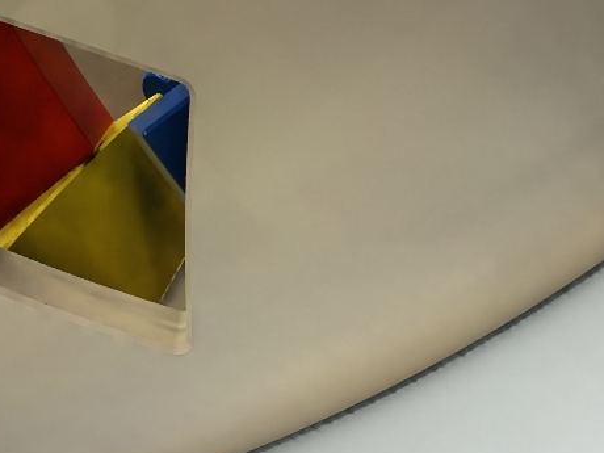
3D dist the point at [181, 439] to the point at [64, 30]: 0.06m
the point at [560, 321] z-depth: 0.06m
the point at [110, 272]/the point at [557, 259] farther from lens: the point at [110, 272]
